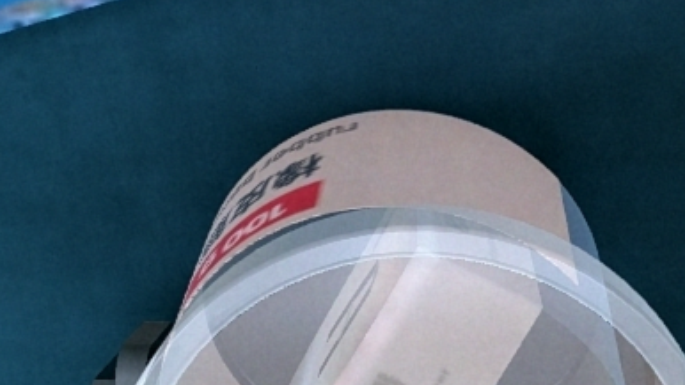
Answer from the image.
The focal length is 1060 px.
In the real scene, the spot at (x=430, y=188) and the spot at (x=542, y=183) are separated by 3.2 cm, point to point.
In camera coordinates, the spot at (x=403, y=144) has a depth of 18.5 cm.
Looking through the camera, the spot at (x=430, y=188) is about 17.0 cm away.
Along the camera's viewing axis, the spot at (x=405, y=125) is 19.3 cm out.
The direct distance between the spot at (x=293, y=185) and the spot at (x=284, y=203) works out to 0.6 cm.
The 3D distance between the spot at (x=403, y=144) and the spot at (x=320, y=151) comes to 1.5 cm.
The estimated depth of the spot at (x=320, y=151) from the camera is 18.9 cm.
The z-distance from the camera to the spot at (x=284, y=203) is 17.5 cm.
